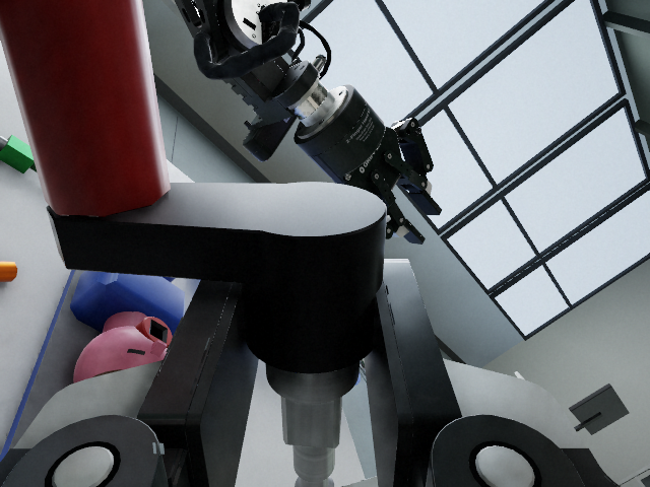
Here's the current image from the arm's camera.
Order the point at [354, 224] and the point at [42, 297] by distance to the camera: which is closest? the point at [354, 224]
what is distance of the crank at pixel [293, 282] to the camera about 60 mm
How far into the scene is the point at [264, 356], counting from the camera? about 68 mm
Who's farther from the camera here, the point at [267, 431] or the point at [138, 135]? the point at [267, 431]
Checking: how far is the point at [166, 320] from my camera right now? about 341 mm
Depth of the point at [348, 384] from the viewer? about 75 mm
Tell me the distance between the crank at pixel [293, 282] and the point at [138, 135]. about 28 mm
